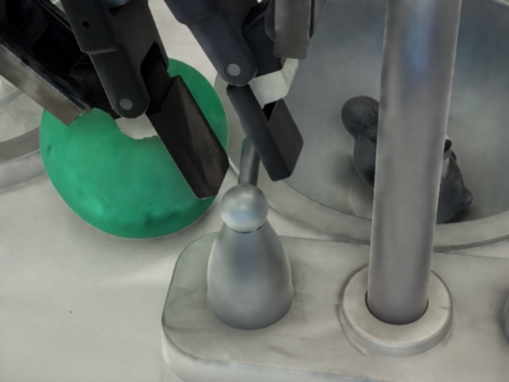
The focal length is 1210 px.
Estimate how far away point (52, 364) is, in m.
0.417
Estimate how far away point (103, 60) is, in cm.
37.0
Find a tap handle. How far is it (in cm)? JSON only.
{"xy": [244, 268], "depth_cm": 38.8}
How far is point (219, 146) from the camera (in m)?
0.409
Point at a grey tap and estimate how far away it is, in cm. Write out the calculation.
Position in the image: (398, 201)
Endpoints: (376, 156), (442, 163)
Span in the image = √((442 − 376)² + (163 − 156)²) = 66 px
Physical span ≈ 1.9 cm
Depth = focal length × physical span ÷ span in the image = 1210 × 1.9 ÷ 66 = 34.8 cm
